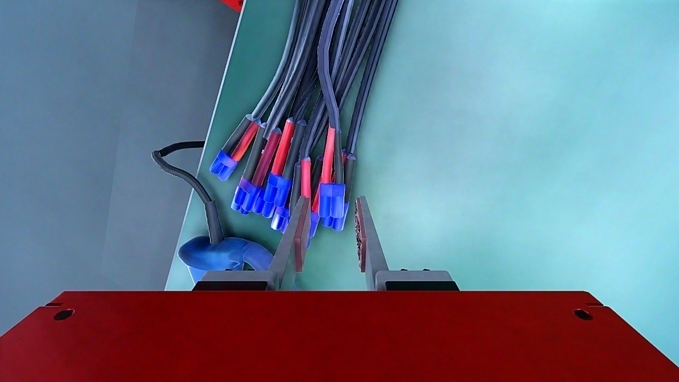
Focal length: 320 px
How far into the scene is the heat gun cord located at column 156, row 155, counting from the camera in inches?
Roughly 10.8 in.
What's the range from the camera to the connector cable located at column 337, row 189 in inches?
I'd say 8.8 in.
Which one is less deep in the scene, the surface at column 327, row 304 or the surface at column 597, row 3?
The surface at column 327, row 304, by the look of it.
how far the heat gun cord located at column 156, row 155 from the connector cable located at column 337, row 189
Answer in inches.
My estimate is 6.6 in.
Is the grey cable located at column 327, row 87 or the surface at column 269, row 354 the nearer one?
The surface at column 269, row 354.
Work out how far the surface at column 317, row 175 is from the camera's viewpoint. Answer in inches.
It's 9.4 in away.
Which of the two, the surface at column 394, row 144 or the surface at column 145, row 165, is further from the camera?
The surface at column 145, row 165 is farther.
